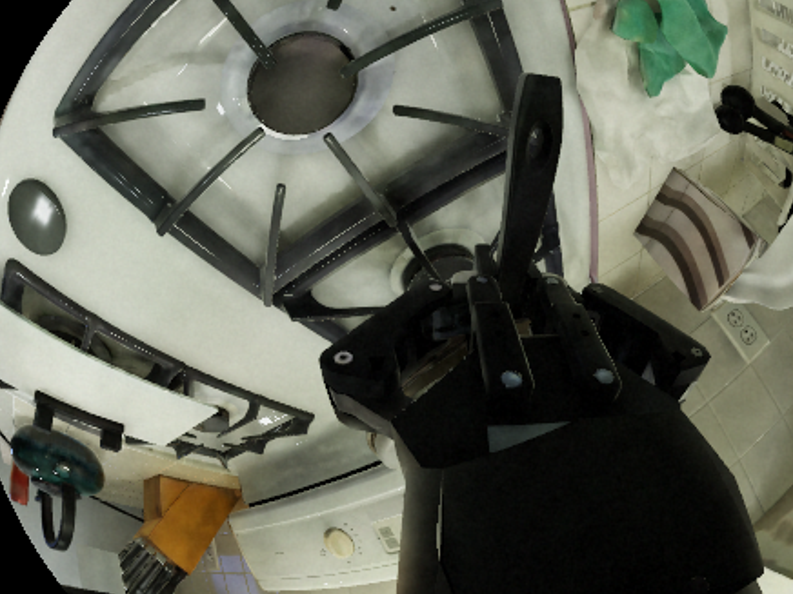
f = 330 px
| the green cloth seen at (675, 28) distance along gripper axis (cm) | 4.4 |
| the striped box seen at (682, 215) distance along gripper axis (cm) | 13.8 |
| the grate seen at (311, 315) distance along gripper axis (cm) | 4.8 |
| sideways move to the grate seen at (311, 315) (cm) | left: 13.6 |
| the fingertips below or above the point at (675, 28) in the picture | below |
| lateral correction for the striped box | right |
